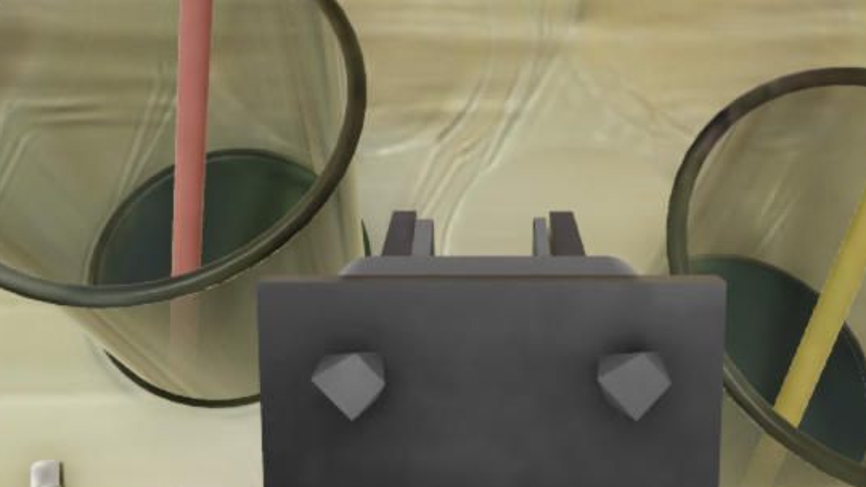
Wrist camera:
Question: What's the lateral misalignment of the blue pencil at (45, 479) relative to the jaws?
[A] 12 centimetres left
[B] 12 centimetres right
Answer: A

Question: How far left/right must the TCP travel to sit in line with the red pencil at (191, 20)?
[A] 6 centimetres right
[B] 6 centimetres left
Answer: B

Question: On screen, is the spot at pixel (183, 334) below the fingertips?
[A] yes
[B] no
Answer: A

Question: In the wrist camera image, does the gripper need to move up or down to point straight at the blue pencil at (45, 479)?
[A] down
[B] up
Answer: A

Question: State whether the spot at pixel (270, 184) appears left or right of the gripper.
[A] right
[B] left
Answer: B

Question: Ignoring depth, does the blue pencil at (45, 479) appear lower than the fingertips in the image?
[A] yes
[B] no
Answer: A

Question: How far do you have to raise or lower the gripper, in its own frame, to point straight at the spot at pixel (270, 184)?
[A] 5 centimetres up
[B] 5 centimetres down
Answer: B

